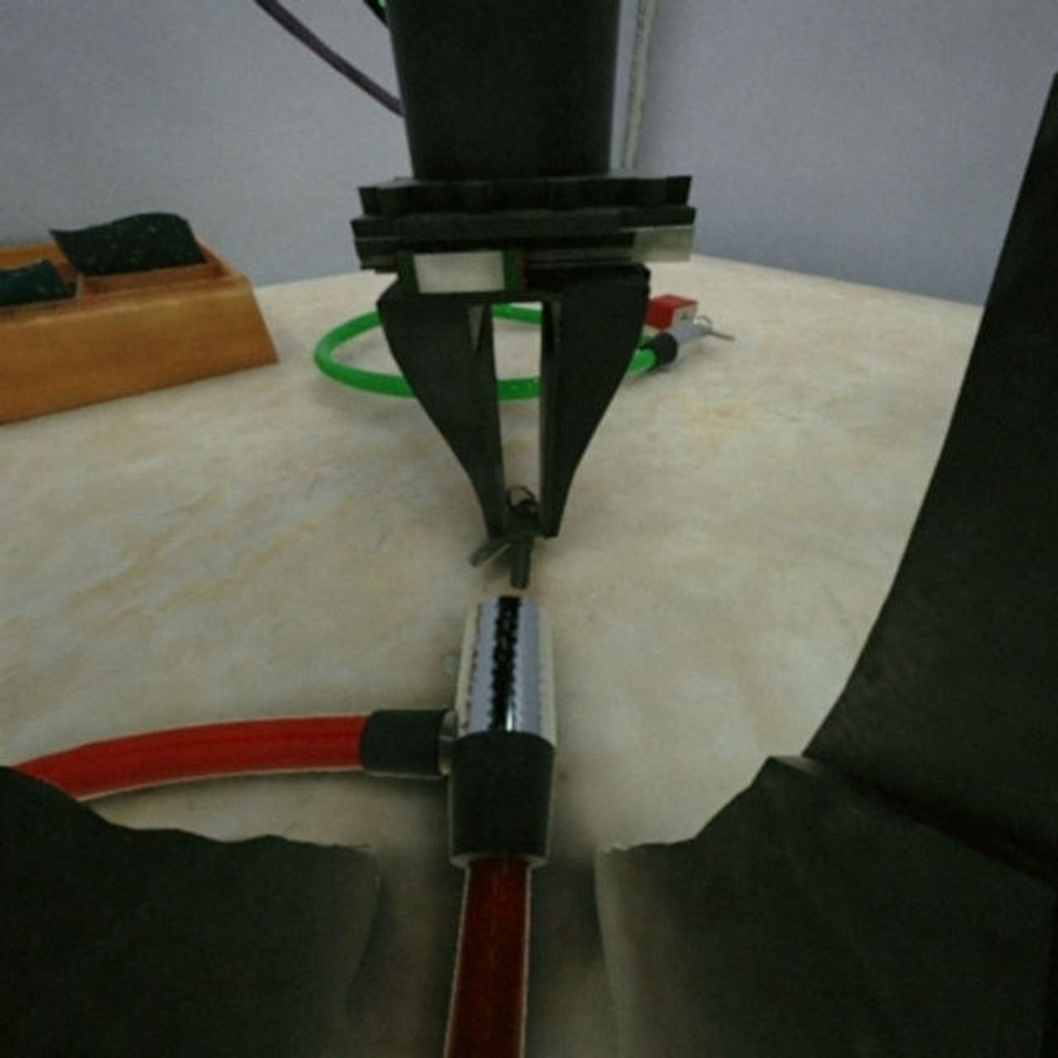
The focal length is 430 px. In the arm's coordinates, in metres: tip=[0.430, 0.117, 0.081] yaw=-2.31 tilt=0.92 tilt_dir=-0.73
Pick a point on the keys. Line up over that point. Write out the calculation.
Keys: at (526, 533)
Where the gripper would land: (488, 848)
Offset right in the picture: about 0.008 m
Offset up in the picture: about 0.092 m
Picture right, in the arm's axes = (cos(yaw), sin(yaw)) = (cos(-2.31), sin(-2.31)) = (-0.674, -0.739)
Picture up, in the arm's axes = (-sin(yaw), cos(yaw)) = (0.739, -0.674)
Move = offset right * picture right + offset up * picture up = 0.008 * (-0.674, -0.739) + 0.092 * (0.739, -0.674) = (0.063, -0.068) m
Goal = tip + move = (0.430, 0.117) + (0.063, -0.068) = (0.493, 0.049) m
Distance to move = sqrt(0.063^2 + (-0.068)^2) = 0.093 m
Lined up to begin with (within 0.02 m)? 0.093 >= 0.02, so no
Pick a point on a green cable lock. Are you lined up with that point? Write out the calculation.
Green cable lock: at (668, 344)
Where the gripper would land: (488, 848)
Offset right in the picture: about 0.102 m
Offset up in the picture: about 0.271 m
Picture right, in the arm's axes = (cos(yaw), sin(yaw)) = (cos(-2.31), sin(-2.31)) = (-0.674, -0.739)
Picture up, in the arm's axes = (-sin(yaw), cos(yaw)) = (0.739, -0.674)
Move = offset right * picture right + offset up * picture up = 0.102 * (-0.674, -0.739) + 0.271 * (0.739, -0.674) = (0.132, -0.258) m
Goal = tip + move = (0.430, 0.117) + (0.132, -0.258) = (0.562, -0.141) m
Distance to move = sqrt(0.132^2 + (-0.258)^2) = 0.290 m
Lined up (within 0.02 m)? 0.290 >= 0.02, so no
